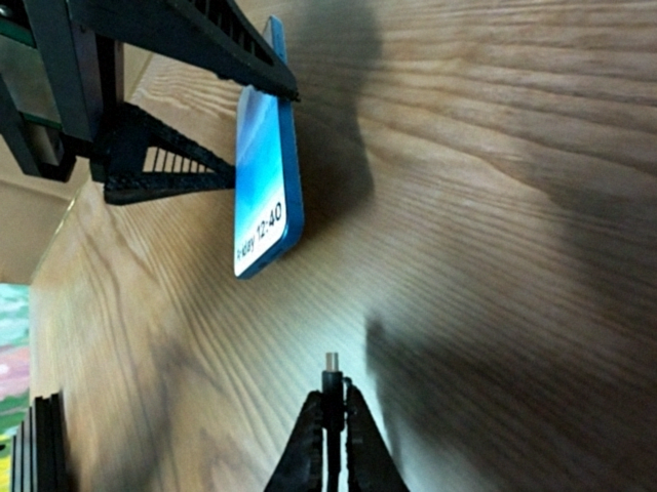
Query: Depth estimate for the cable plug located at [331, 385], please. Roughly is fine. Tell me briefly.
Result: Estimated at 0.09 meters.
Query: Depth estimate for the blue phone located at [270, 182], please. Roughly is fine. Tell me briefly.
Result: Estimated at 0.11 meters.
Query: Depth estimate for the spot at pixel [542, 31], please. Roughly is fine. Tell me briefly.
Result: Estimated at 0.11 meters.
Query: Depth estimate for the spot at pixel [440, 171], please. Roughly is fine. Tell me briefly.
Result: Estimated at 0.12 meters.
Query: Depth estimate for the spot at pixel [94, 303], please. Roughly is fine. Tell me briefly.
Result: Estimated at 0.30 meters.
Query: Depth estimate for the spot at pixel [97, 468], please. Roughly is fine. Tell me briefly.
Result: Estimated at 0.20 meters.
Query: Estimate depth: the spot at pixel [434, 283]. Roughly is fine. Tell me briefly.
Result: The depth is 0.11 meters.
Query: Find the distance between the spot at pixel [434, 283] and the cable plug located at [331, 385]. Roughly is fine. Tell me briefly.
Result: Around 0.06 meters, point to point.
